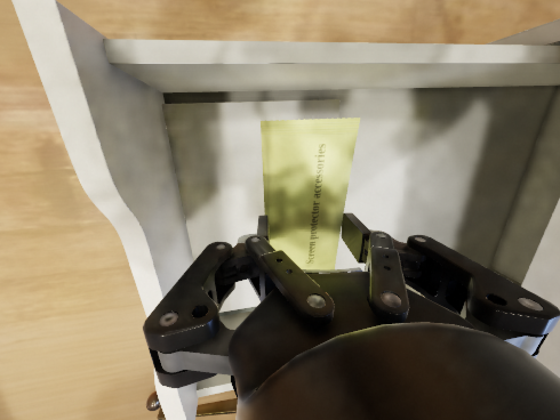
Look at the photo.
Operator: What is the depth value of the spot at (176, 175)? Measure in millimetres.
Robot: about 233 millimetres
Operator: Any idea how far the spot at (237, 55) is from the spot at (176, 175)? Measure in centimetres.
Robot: about 14.0 centimetres
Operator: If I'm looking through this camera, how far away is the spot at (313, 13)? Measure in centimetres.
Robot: about 51.1 centimetres
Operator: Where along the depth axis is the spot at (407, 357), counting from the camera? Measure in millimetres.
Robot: about 35 millimetres
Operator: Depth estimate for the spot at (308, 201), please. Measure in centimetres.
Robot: about 16.0 centimetres
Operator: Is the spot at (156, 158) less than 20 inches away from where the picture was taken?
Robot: yes
